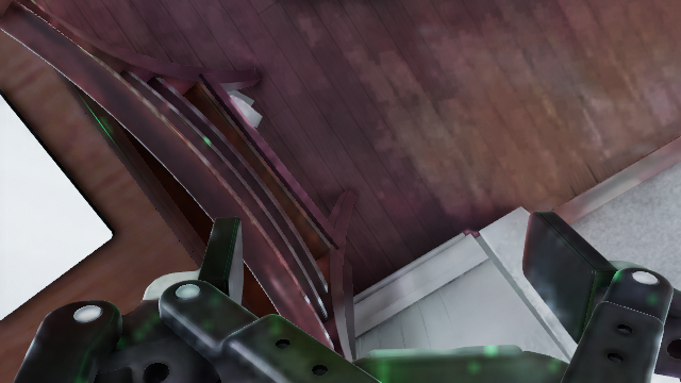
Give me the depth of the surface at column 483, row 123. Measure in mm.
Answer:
The surface at column 483, row 123 sits 1252 millimetres from the camera.
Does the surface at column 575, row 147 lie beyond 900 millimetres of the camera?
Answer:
yes
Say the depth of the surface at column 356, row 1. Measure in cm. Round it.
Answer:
The estimated depth of the surface at column 356, row 1 from the camera is 121 centimetres.
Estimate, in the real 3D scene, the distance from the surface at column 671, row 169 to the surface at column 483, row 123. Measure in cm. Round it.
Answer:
The real-world distance between the surface at column 671, row 169 and the surface at column 483, row 123 is approximately 45 centimetres.
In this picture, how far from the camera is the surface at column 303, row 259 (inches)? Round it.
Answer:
The range from the camera to the surface at column 303, row 259 is 27 inches.
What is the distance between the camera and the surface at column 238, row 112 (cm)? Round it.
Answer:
From the viewpoint of this photo, the surface at column 238, row 112 is 91 centimetres away.
